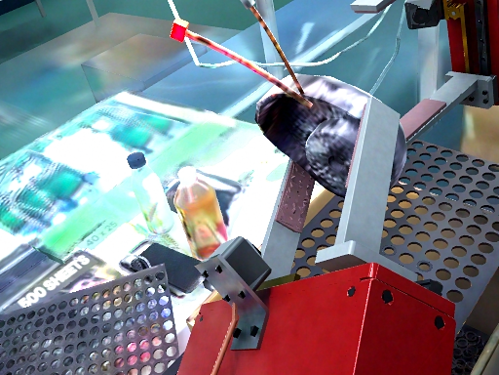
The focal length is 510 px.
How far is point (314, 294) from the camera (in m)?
0.208
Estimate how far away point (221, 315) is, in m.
0.281
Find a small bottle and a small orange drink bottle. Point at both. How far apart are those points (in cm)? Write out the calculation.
Small bottle: pixel (157, 221), depth ~ 90.5 cm
Small orange drink bottle: pixel (200, 216), depth ~ 78.2 cm
Gap across the image ~ 9.0 cm
Depth gap = 90.5 - 78.2 = 12.3 cm
Straight-line distance = sqrt(gap across the image**2 + depth gap**2) = sqrt(9.0**2 + 12.3**2) = 15.2 cm
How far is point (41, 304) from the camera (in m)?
0.816
